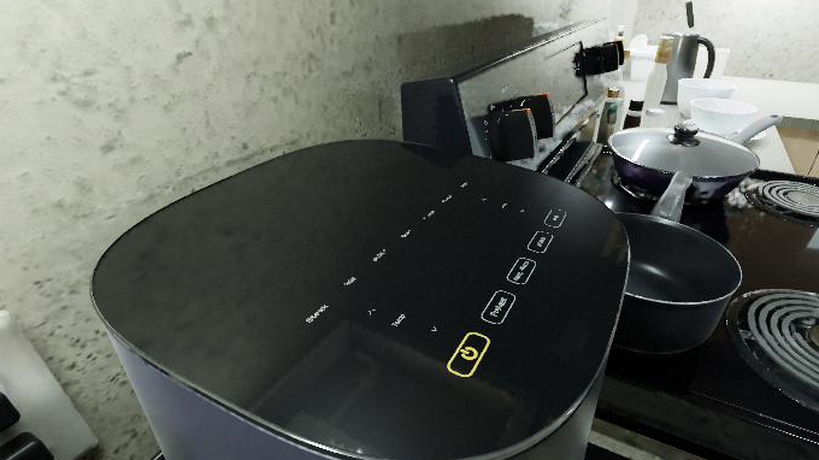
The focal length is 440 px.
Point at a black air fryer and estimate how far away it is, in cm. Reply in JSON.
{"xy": [505, 289], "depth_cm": 21.1}
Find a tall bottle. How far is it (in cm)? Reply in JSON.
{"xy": [652, 83], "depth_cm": 112.2}
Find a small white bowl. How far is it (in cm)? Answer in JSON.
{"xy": [684, 100], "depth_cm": 148.3}
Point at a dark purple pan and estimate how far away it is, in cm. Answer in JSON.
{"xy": [643, 178], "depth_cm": 80.4}
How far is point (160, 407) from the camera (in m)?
0.185
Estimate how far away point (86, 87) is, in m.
0.242
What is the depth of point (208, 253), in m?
0.221
